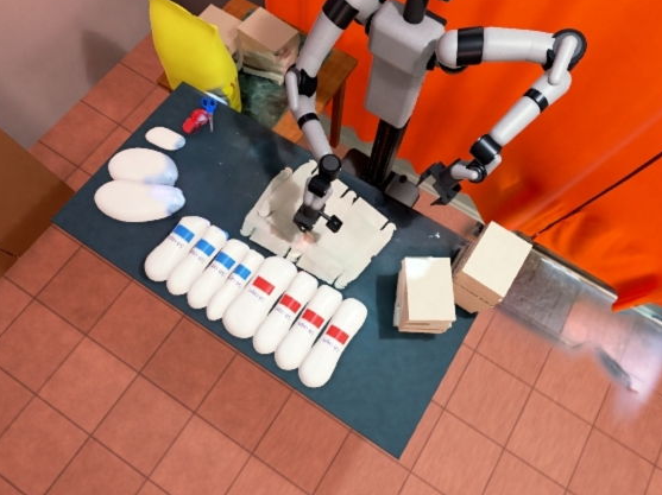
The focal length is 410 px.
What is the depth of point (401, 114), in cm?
142.5
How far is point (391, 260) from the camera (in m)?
1.452
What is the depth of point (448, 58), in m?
1.046
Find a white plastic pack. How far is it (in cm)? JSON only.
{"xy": [150, 163], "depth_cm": 145.4}
